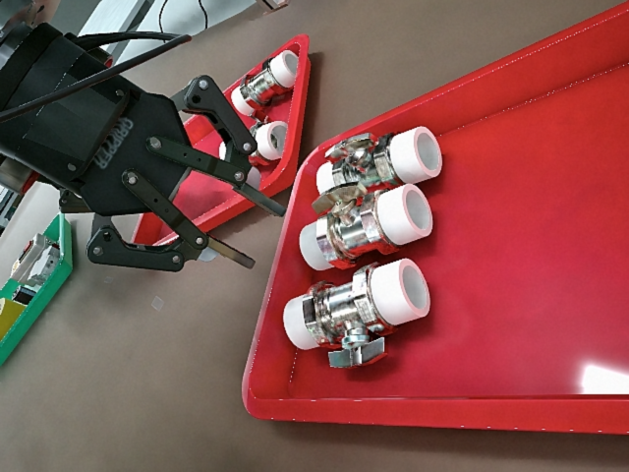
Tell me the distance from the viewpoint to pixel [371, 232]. about 368 mm
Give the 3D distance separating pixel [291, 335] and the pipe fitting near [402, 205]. about 126 mm
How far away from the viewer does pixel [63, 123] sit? about 268 mm
